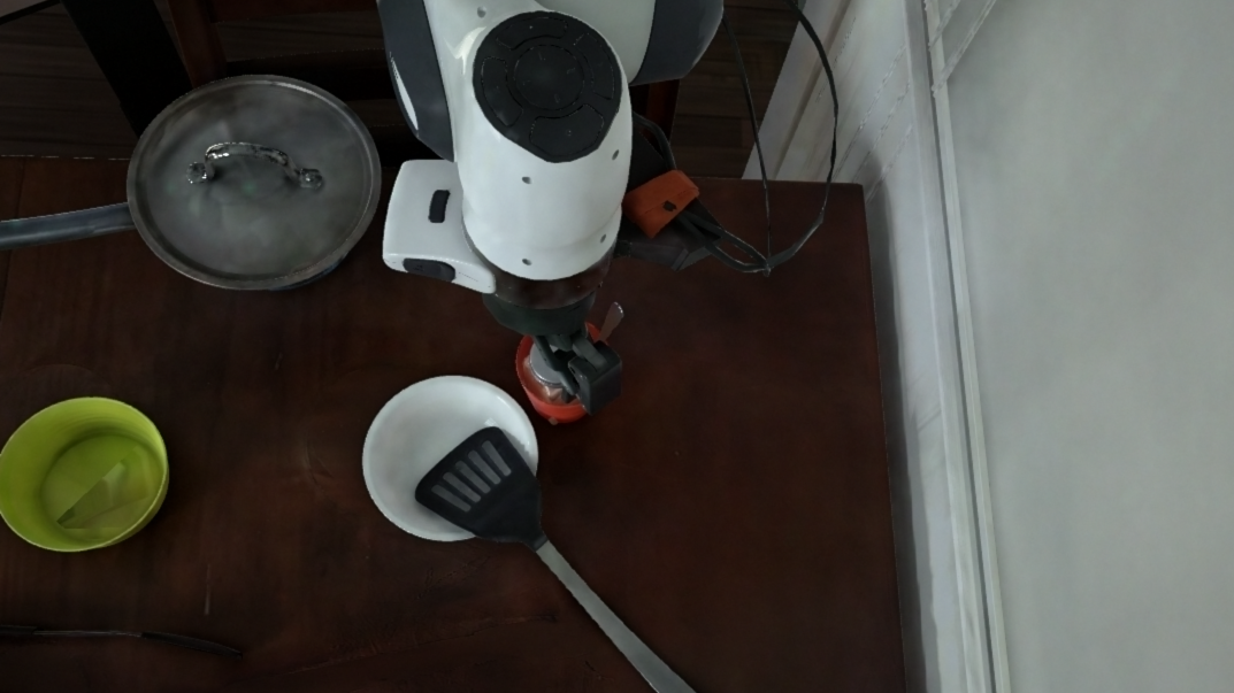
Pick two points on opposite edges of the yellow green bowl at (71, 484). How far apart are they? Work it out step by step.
True span ~ 11.7 cm
Edges: (84, 397), (84, 550)
Apparent span = 550 - 397 = 153 px
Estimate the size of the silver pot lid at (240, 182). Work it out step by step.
True span ~ 19.4 cm
Edges: (126, 182), (381, 182)
Apparent span = 381 - 126 = 255 px
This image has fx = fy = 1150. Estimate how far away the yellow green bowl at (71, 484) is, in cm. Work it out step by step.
Distance from the camera = focal length * true span / apparent span = 1150 * 11.7 / 153 = 87.9 cm
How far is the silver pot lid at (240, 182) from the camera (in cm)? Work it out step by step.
Distance from the camera = focal length * true span / apparent span = 1150 * 19.4 / 255 = 87.5 cm
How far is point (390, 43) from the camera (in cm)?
57.4
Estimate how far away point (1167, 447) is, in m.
0.625
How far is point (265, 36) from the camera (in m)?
1.891
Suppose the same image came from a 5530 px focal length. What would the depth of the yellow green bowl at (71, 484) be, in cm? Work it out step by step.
Distance from the camera = focal length * true span / apparent span = 5530 * 11.7 / 153 = 422.9 cm
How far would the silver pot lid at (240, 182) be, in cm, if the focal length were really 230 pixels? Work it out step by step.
Distance from the camera = focal length * true span / apparent span = 230 * 19.4 / 255 = 17.5 cm
